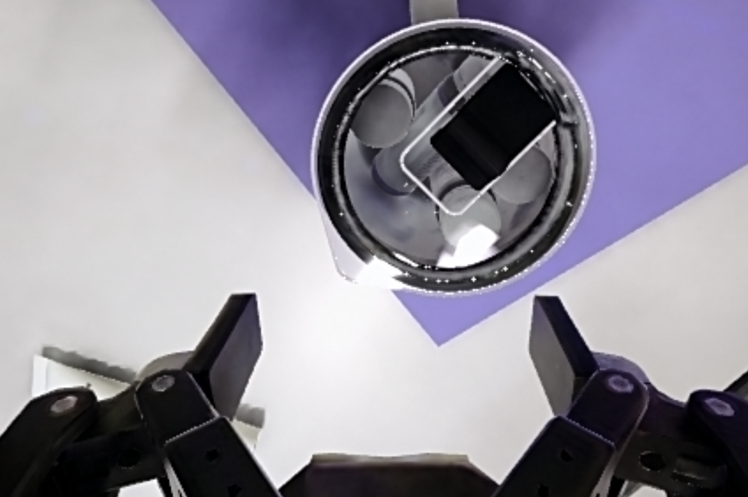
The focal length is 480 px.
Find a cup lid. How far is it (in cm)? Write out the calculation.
Location: (427, 131)
Opposite edges: (310, 157), (595, 157)
Apparent size = 595 - 310 = 285 px
Real size ~ 8.5 cm
Depth = focal length * real size / apparent size = 480 * 8.5 / 285 = 14.3 cm
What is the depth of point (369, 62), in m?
0.133
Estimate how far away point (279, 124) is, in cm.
24.2
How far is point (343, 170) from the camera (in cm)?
15.1
